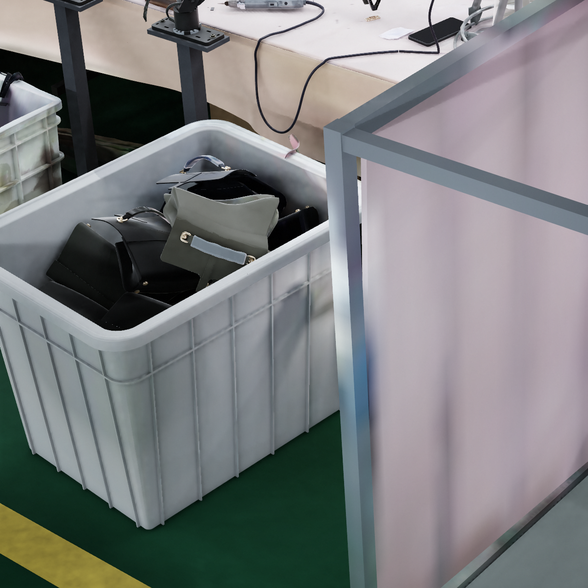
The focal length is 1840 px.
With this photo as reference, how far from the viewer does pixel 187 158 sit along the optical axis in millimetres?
4602

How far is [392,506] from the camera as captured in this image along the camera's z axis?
11.272 feet

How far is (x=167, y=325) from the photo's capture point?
387.4 centimetres

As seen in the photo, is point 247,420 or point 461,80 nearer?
point 461,80

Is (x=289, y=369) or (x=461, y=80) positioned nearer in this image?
(x=461, y=80)

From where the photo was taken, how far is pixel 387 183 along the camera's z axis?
10.126 feet

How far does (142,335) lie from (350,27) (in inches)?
48.52

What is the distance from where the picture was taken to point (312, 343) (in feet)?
14.278

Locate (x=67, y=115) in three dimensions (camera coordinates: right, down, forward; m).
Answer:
(-0.742, -0.583, 6.026)

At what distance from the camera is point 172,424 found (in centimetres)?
409.7

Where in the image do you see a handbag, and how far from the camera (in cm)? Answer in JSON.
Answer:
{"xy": [229, 228], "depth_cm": 414.1}

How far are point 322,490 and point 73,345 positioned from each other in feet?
2.330

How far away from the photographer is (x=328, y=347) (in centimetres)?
440.5

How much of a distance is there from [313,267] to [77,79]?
117.2 cm

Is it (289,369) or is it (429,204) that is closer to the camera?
(429,204)

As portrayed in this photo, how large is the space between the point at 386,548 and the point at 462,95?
0.881m

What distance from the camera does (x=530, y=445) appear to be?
3.795 meters

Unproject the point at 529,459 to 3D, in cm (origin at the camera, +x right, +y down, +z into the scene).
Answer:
(48.9, 34.3, 381.2)
